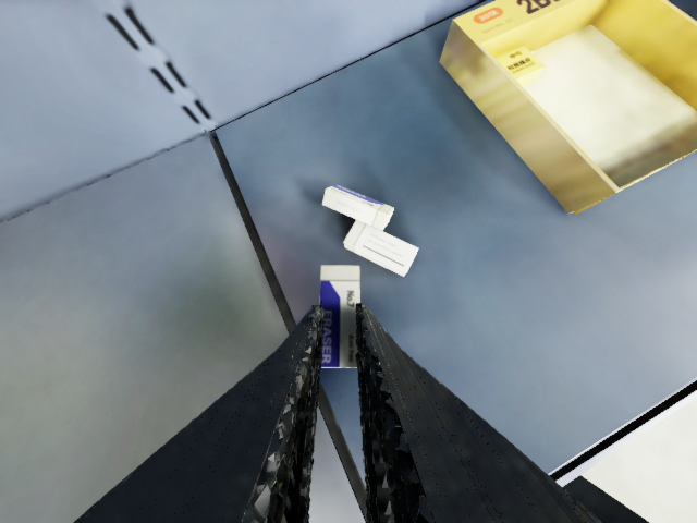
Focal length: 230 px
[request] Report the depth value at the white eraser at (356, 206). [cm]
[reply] approx. 13.8 centimeters
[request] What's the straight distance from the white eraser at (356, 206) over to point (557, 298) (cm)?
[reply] approx. 12.8 centimeters
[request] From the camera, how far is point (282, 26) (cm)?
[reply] approx. 15.4 centimeters
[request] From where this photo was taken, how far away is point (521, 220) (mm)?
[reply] approx. 148 millimeters
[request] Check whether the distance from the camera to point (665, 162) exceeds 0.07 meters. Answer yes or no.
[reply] yes
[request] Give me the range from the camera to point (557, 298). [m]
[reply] approx. 0.135 meters
